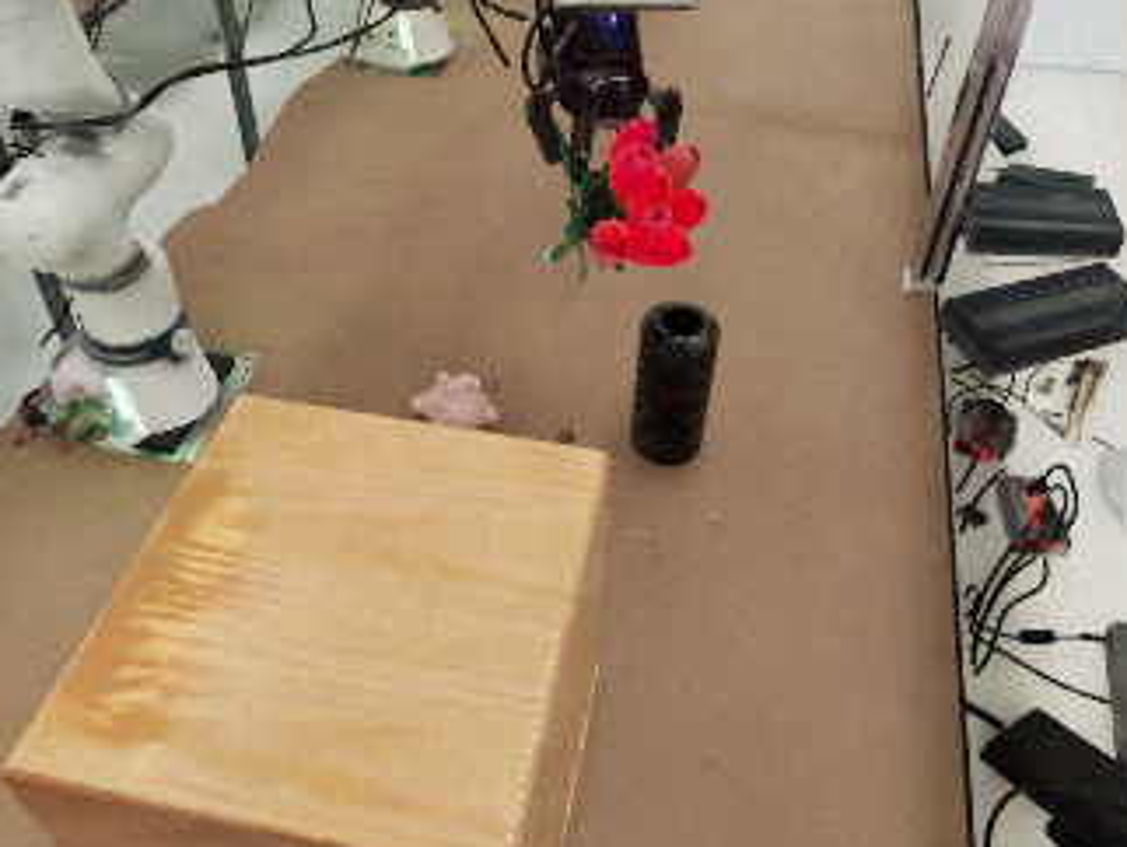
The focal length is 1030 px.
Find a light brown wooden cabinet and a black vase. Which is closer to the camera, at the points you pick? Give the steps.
Light brown wooden cabinet: pixel (285, 670), depth ≈ 70.1 cm
Black vase: pixel (673, 414), depth ≈ 121.4 cm
Compare the depths: 70.1 < 121.4
Answer: light brown wooden cabinet
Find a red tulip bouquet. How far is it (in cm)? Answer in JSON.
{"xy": [659, 229], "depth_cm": 77.4}
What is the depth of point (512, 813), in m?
0.631
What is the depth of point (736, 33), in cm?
218.8
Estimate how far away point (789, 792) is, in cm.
98.5
